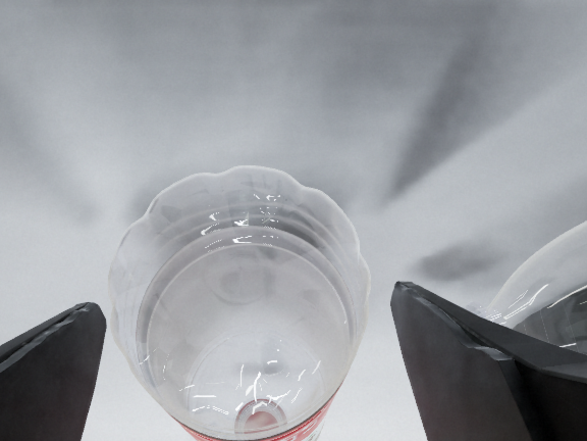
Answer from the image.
Say the depth of the clear plastic bottle seen at x=254, y=305. [centimetres]
=> 11
Nearer to camera: point x=93, y=331, or point x=439, y=256?
=> point x=93, y=331
8.8 centimeters — is point x=372, y=104 closer than that to the camera?
=> no
does point x=427, y=44 sit further than 5.5 centimeters away from the lens
=> yes
Where along the depth axis is point x=275, y=160, counting from the camera (centimetres)?
=> 13
Estimate the distance between the camera and point x=492, y=332. [centimetres]
=> 10
